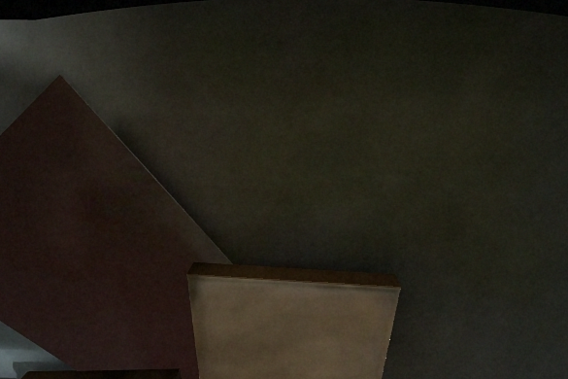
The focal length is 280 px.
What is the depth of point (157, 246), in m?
0.072
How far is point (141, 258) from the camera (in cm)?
7.3
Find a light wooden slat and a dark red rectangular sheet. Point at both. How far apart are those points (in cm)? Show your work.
Light wooden slat: pixel (330, 357), depth ≈ 7.8 cm
Dark red rectangular sheet: pixel (65, 203), depth ≈ 6.8 cm
Gap in the image plane ≈ 7.9 cm
Depth gap = 7.8 - 6.8 = 1.0 cm
Straight-line distance = √(gap in the image plane² + depth gap²) = √(7.9² + 1.0²) = 8.0 cm
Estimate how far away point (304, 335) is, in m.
0.075
